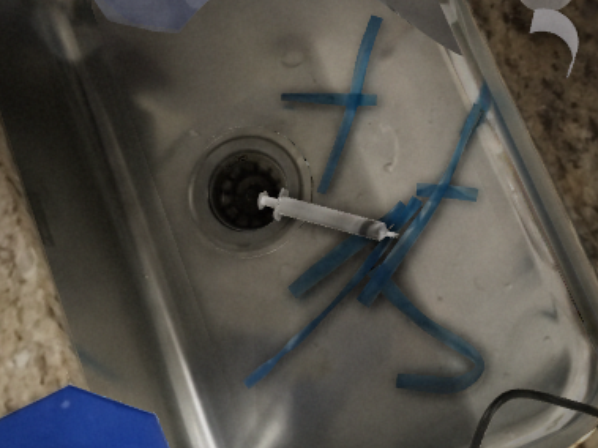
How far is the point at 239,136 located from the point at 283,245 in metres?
0.106

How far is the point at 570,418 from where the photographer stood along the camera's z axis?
23.10 inches

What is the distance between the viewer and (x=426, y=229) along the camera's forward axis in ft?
2.149

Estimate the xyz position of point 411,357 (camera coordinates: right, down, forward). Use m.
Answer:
(0.091, 0.106, 0.642)

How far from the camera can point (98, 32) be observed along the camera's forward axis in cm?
76.0

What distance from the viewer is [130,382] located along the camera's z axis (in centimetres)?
61.8

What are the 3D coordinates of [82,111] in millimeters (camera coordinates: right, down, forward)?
(-181, -99, 738)

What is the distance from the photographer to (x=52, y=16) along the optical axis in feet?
2.503

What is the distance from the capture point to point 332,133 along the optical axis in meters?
0.692

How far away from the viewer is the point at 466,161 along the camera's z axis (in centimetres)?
65.1

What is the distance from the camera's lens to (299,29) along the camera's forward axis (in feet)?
2.342

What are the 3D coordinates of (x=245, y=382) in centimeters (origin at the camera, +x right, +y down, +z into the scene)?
(-3.9, 12.7, 67.5)

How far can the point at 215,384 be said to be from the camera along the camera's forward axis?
0.681 metres
